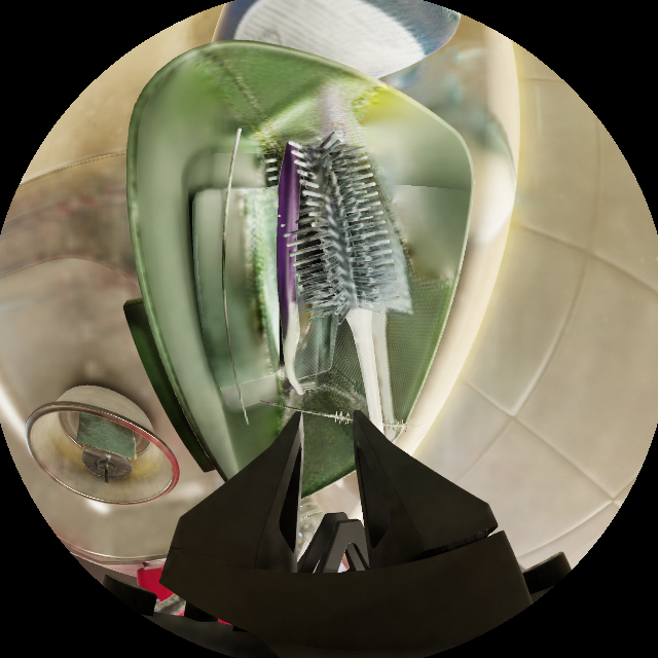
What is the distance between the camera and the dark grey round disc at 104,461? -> I'd say 7.9 inches.
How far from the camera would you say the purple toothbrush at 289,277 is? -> 4.3 inches, roughly.
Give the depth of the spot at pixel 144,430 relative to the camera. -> That's 7.8 inches.
